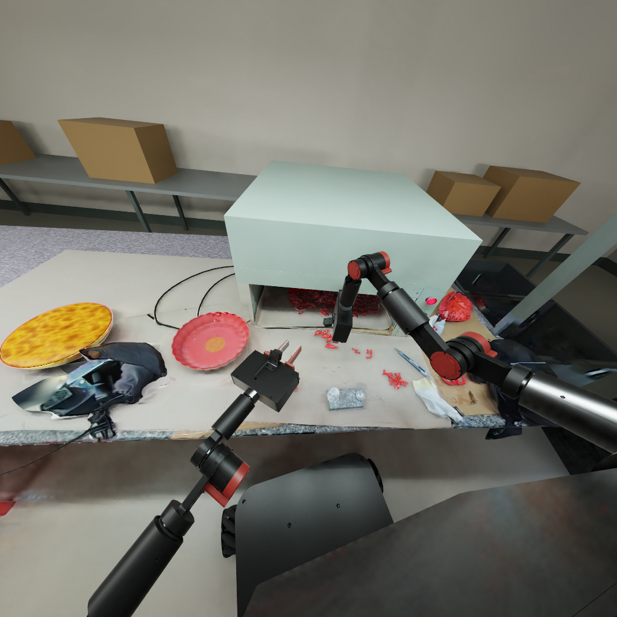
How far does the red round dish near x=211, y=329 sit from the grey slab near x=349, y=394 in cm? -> Best guess: 55.9 cm.
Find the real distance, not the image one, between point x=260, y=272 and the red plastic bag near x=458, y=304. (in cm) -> They're about 90.1 cm apart.
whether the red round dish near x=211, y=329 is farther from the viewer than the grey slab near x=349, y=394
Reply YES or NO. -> YES
